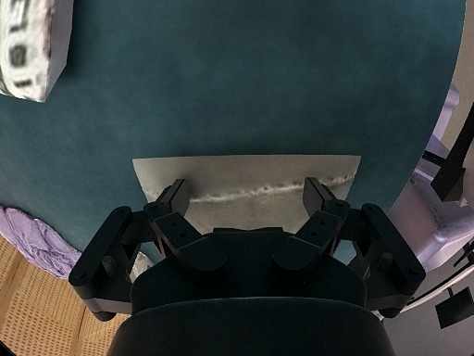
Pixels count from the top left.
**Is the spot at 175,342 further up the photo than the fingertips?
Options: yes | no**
no

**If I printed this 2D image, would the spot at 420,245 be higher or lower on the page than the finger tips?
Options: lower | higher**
lower

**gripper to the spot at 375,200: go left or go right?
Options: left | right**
right

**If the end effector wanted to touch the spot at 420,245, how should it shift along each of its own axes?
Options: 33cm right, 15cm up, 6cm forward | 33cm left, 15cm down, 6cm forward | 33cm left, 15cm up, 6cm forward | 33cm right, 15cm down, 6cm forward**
33cm right, 15cm down, 6cm forward

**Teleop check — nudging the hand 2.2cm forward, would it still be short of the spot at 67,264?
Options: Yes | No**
Yes

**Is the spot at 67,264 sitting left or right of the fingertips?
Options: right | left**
left

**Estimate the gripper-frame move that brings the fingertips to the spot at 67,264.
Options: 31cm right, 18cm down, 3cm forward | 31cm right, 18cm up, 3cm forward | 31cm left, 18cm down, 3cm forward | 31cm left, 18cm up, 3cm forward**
31cm left, 18cm down, 3cm forward

